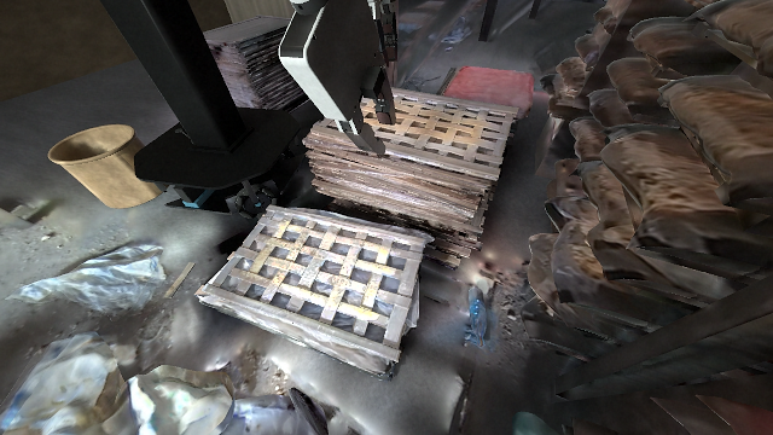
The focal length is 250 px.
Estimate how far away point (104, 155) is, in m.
0.939
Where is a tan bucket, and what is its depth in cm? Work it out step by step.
Location: (97, 170)
Endpoints: (88, 129), (119, 208)
Span in pixels = sqrt((119 - 88)**2 + (208 - 129)**2) = 85 px
Real span ~ 35.1 cm
Depth = focal length * real span / span in pixels = 250 * 35.1 / 85 = 103.2 cm
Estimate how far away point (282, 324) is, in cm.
60.8
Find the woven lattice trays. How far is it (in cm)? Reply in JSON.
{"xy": [401, 131], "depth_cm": 72.1}
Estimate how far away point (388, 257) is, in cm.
69.0
